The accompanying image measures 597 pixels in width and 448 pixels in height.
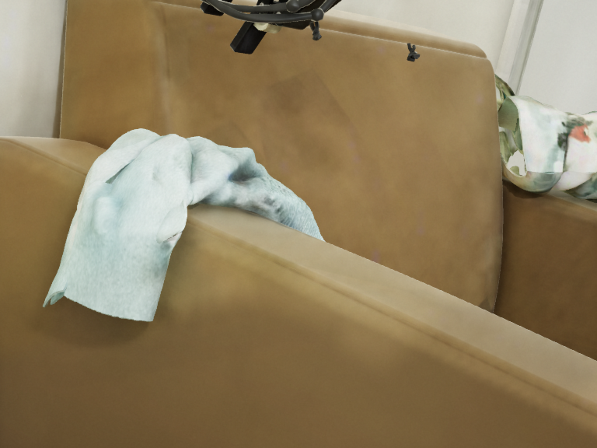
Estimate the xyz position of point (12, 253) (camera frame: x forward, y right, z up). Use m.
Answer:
(1.060, -0.246, -0.026)

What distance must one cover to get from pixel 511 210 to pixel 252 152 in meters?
0.580

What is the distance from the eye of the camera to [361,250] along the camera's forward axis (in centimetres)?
125.0

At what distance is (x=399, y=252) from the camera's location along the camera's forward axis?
1300 millimetres

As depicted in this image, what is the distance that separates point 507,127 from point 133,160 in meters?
0.737

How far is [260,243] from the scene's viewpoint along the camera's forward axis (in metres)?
0.901

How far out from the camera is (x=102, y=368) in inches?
38.78

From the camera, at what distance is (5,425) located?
1072 mm

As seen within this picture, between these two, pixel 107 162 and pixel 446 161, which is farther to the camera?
pixel 446 161

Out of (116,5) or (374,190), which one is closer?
(116,5)

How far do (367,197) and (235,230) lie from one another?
35.2cm

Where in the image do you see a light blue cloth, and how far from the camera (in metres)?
[137,251], 0.902 metres

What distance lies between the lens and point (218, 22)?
1.143m

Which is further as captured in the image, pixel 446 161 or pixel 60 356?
pixel 446 161

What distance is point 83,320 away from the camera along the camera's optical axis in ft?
3.282

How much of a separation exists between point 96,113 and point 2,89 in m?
0.094

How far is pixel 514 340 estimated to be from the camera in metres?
0.798

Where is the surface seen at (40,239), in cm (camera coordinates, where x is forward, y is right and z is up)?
(103.6, -21.7, -1.3)
